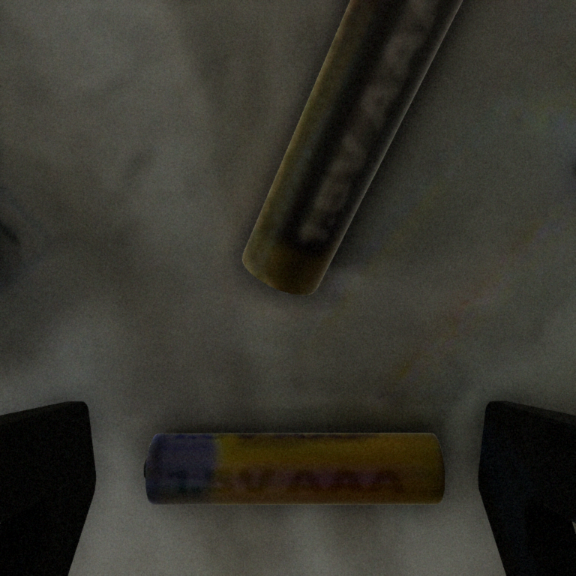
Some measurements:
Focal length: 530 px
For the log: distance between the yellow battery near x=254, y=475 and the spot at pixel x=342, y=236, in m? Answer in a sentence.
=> The Euclidean distance from the yellow battery near x=254, y=475 to the spot at pixel x=342, y=236 measures 0.037 meters.
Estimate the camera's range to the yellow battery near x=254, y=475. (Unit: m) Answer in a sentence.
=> The camera is separated from the yellow battery near x=254, y=475 by 0.075 meters.
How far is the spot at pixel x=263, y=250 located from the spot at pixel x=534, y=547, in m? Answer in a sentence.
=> As the crow flies, the spot at pixel x=263, y=250 to the spot at pixel x=534, y=547 is 0.047 meters.
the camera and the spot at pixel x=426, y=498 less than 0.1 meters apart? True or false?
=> True
